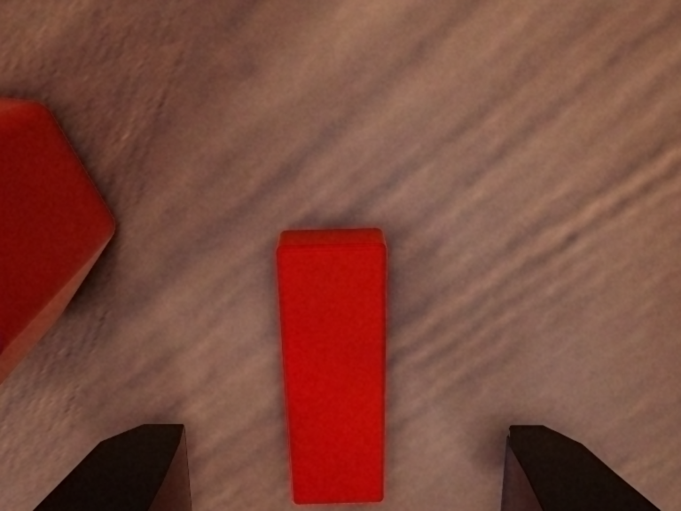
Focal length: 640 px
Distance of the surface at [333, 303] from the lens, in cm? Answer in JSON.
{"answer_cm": 9.9}
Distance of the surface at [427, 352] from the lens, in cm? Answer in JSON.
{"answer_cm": 11.3}
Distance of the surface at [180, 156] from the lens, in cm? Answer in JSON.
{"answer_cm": 10.0}
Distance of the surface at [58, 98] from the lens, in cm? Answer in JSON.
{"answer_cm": 9.6}
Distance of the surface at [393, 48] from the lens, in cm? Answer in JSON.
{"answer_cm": 9.4}
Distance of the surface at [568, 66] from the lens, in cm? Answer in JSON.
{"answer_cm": 9.6}
